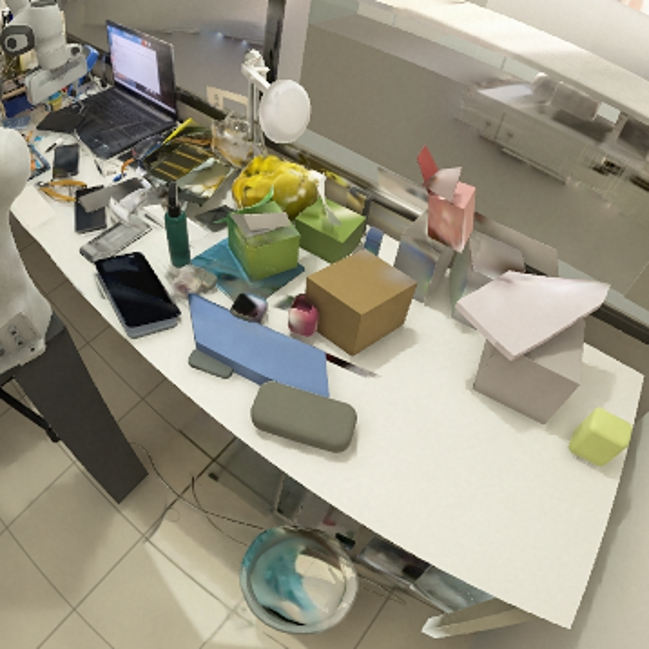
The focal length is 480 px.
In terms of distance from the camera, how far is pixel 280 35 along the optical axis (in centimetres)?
89.0

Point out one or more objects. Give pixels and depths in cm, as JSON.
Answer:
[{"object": "black tablet", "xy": [138, 294], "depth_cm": 86.4}, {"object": "brown carton", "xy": [368, 309], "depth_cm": 76.6}, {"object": "laptop", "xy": [107, 109], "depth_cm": 125.9}, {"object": "black gold-striped rectangle", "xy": [187, 162], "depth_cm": 103.3}, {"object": "green carton", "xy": [265, 245], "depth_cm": 87.1}]

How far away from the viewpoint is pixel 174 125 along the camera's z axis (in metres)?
1.245

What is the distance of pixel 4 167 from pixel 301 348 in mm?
542

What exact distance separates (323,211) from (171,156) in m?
0.391

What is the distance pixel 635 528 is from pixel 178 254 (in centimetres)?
98.9

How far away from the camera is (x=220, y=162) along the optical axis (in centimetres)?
110.0

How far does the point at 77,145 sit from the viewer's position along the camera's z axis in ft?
3.739

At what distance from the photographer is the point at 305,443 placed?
2.385ft

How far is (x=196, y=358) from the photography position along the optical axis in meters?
0.804

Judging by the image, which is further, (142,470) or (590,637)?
(142,470)

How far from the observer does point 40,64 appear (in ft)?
3.265

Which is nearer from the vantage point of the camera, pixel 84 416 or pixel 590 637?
pixel 590 637

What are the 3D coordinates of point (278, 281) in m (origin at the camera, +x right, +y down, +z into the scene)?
(-0.090, -0.081, 0.935)

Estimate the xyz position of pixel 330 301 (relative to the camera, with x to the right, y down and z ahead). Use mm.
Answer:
(10, -37, 792)

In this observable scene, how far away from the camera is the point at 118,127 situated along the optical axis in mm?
1203

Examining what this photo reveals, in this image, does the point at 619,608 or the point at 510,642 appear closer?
the point at 619,608

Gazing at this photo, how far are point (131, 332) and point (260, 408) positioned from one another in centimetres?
28.0
